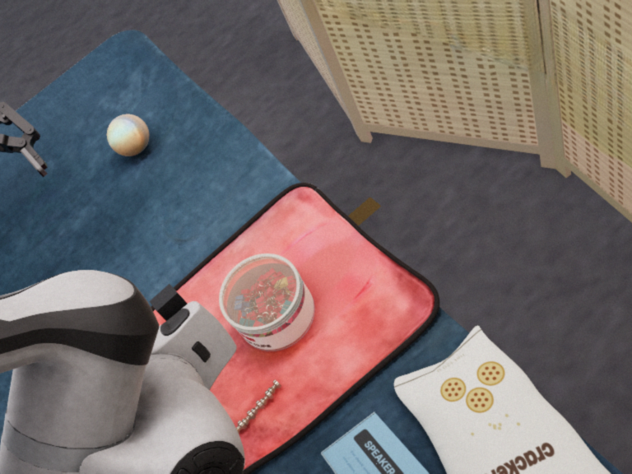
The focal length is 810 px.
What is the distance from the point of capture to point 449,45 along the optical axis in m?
1.71

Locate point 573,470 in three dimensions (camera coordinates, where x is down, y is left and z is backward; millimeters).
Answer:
(236, -259, -830)

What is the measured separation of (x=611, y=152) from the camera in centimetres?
163.3

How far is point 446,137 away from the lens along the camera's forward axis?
1.99 m

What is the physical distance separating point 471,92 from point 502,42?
18.6 centimetres

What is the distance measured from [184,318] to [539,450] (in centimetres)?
39.7

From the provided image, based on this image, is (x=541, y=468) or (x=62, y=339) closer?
(x=62, y=339)

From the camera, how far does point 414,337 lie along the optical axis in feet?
3.18

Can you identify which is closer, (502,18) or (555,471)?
(555,471)

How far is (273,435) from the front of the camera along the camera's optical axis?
0.96m

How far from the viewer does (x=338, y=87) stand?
77.90 inches

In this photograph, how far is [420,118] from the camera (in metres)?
1.96

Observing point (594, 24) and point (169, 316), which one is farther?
point (594, 24)

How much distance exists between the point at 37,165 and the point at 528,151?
49.48 inches

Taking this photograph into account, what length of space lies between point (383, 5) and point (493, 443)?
42.22 inches

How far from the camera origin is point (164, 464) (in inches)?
22.85

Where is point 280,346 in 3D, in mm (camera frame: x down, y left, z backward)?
(136, 45, -1007)
